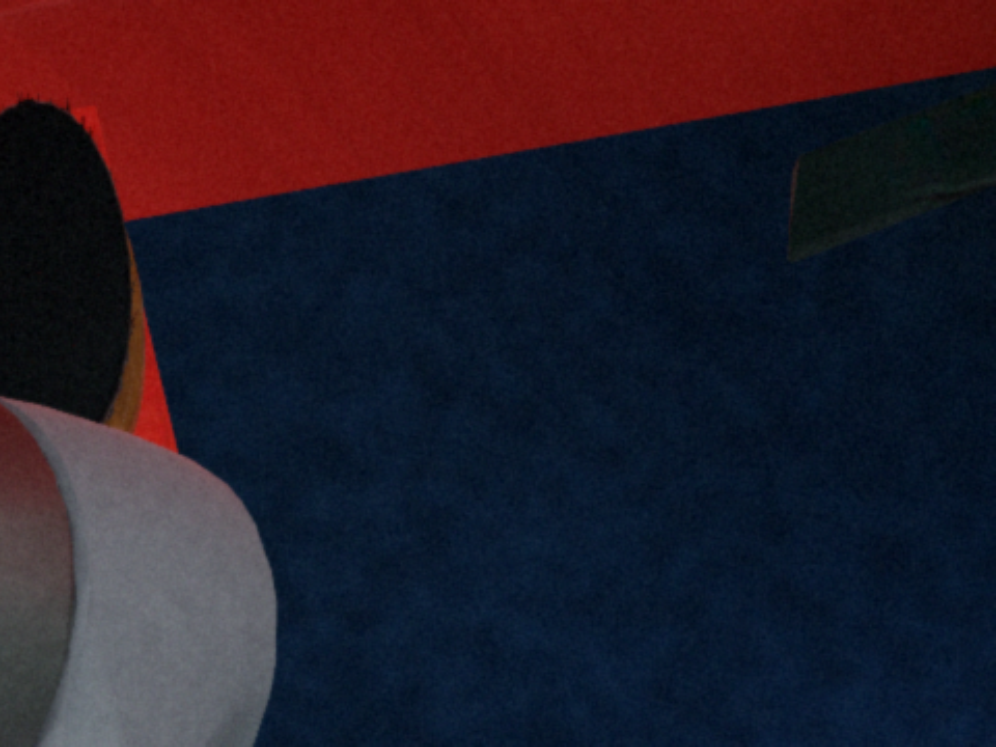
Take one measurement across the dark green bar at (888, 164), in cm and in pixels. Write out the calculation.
True span ≈ 5.3 cm
Edge pixels: (875, 128), (909, 217)
Span in pixels = √((909 - 875)² + (217 - 128)²) = 95 px
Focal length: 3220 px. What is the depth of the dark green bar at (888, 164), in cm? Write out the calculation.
Depth = focal length × true span / span in pixels = 3220 × 5.3 / 95 = 179.6 cm
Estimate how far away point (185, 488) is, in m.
0.642
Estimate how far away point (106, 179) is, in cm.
120.1
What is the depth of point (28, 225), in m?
1.194
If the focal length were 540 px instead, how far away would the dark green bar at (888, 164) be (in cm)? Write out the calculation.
Depth = focal length × true span / span in pixels = 540 × 5.3 / 95 = 30.1 cm
